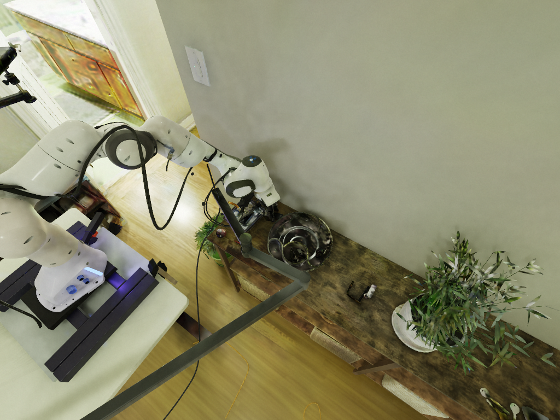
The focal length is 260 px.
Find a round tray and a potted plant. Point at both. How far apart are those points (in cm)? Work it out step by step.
Round tray: pixel (301, 226), depth ≈ 119.9 cm
Potted plant: pixel (421, 324), depth ≈ 66.3 cm
Gap in the image plane ≈ 33.6 cm
Depth gap = 119.9 - 66.3 = 53.6 cm
Straight-line distance = √(gap in the image plane² + depth gap²) = √(33.6² + 53.6²) = 63.3 cm
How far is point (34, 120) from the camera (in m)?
1.672
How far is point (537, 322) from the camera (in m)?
0.894
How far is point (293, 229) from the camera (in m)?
1.189
